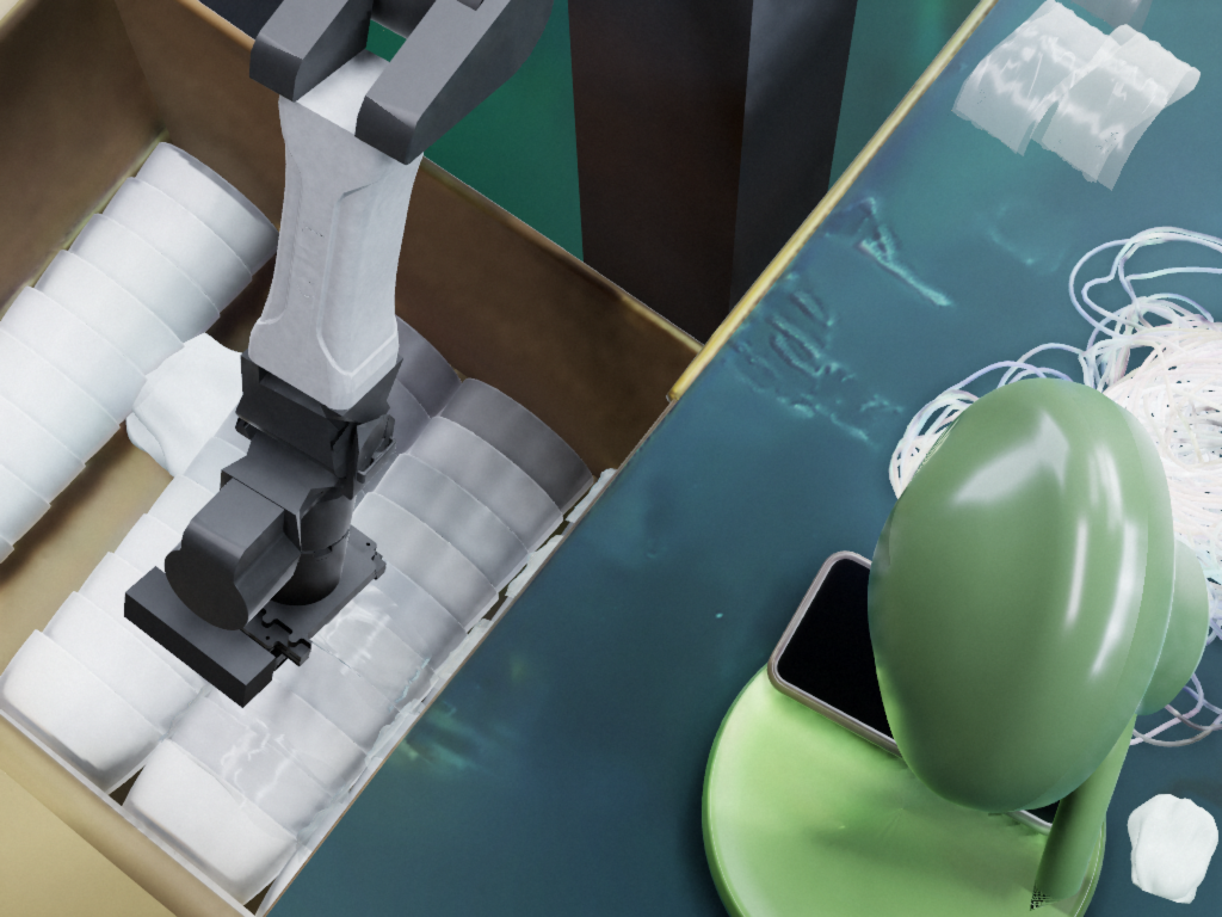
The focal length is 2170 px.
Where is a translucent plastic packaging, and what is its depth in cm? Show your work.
Location: (1097, 106)
Opposite edges: (1082, 78), (1146, 130)
Size in pixels = √((1146 - 1082)² + (130 - 78)²) = 82 px
Actual size ≈ 4.6 cm
Distance = focal length × actual size / size in pixels = 2170 × 4.6 / 82 = 121.7 cm
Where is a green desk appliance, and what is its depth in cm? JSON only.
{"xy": [1060, 604], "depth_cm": 81.8}
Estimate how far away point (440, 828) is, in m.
1.087
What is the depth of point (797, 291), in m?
1.195
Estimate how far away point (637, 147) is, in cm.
153.3
